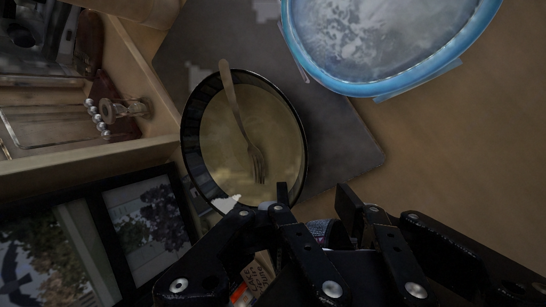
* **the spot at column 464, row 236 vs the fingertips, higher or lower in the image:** lower
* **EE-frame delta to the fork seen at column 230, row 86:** left by 0.08 m; up by 0.08 m; forward by 0.12 m
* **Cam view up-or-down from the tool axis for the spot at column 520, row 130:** up
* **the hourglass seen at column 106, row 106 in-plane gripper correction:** left by 0.31 m; up by 0.05 m
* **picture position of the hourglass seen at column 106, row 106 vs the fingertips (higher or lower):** higher
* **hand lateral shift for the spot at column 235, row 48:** left by 0.08 m
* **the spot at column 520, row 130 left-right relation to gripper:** right
